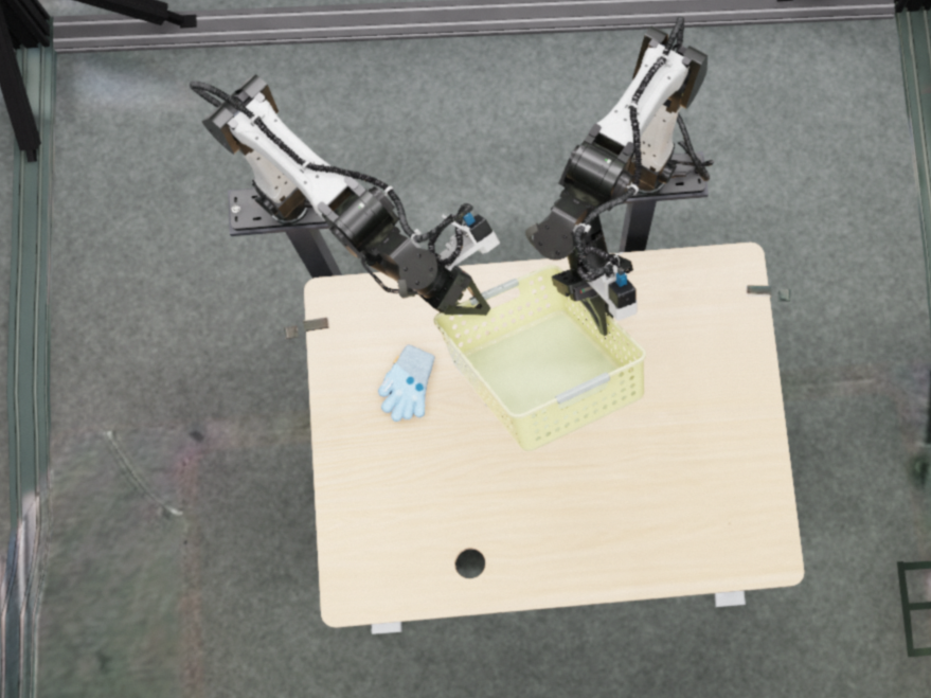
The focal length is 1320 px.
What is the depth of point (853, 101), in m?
3.016
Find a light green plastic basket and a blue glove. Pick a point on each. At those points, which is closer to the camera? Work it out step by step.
Light green plastic basket: pixel (548, 360), depth ≈ 193.9 cm
Blue glove: pixel (409, 393), depth ≈ 221.2 cm
Compare the depths: 193.9 < 221.2
Answer: light green plastic basket
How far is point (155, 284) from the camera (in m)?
2.899
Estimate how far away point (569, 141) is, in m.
2.984
